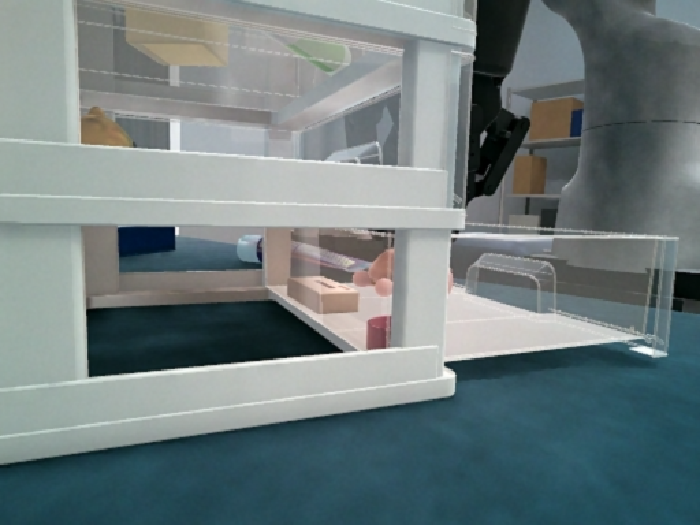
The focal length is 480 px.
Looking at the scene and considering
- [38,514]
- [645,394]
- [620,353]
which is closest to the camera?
[38,514]

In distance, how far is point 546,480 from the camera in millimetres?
125

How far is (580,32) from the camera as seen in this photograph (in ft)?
1.651

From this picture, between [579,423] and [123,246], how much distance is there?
547 mm

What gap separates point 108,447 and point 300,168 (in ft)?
0.311

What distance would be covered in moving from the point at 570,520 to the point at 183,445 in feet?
0.332

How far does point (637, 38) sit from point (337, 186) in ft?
1.442

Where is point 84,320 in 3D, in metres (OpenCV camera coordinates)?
(-0.071, 0.016, 0.129)

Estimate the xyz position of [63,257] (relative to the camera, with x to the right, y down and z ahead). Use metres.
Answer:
(-0.073, -0.001, 0.123)

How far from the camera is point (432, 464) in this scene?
0.429ft

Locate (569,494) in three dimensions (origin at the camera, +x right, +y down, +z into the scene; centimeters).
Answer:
(5.4, 5.7, 11.9)

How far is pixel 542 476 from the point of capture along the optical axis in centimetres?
12.6

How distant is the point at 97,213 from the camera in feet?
0.407

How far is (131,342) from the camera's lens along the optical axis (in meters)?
0.234

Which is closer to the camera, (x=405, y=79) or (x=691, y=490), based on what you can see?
(x=691, y=490)

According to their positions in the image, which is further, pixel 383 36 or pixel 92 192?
pixel 383 36

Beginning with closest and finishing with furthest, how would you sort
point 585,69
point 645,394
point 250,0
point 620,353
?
point 250,0
point 645,394
point 620,353
point 585,69

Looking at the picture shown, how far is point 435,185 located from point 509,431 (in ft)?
0.273

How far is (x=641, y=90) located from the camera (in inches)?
17.54

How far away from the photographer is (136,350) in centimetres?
22.1

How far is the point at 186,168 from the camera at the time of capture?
132 mm

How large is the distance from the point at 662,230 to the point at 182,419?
18.17 inches

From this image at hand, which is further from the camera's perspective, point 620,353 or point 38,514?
point 620,353
